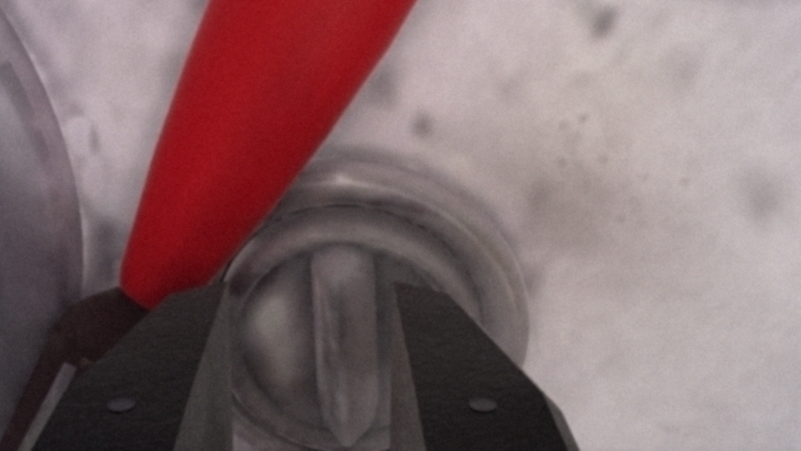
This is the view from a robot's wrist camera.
What is the lateral distance, with direction, from the gripper tips to the spot at (409, 179) in mm? Return JSON. Use signs: + is left.
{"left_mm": -14}

Determine the axial distance between the fingertips and the spot at (409, 179). Report lengths in mm. Return JSON.
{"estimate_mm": 14}

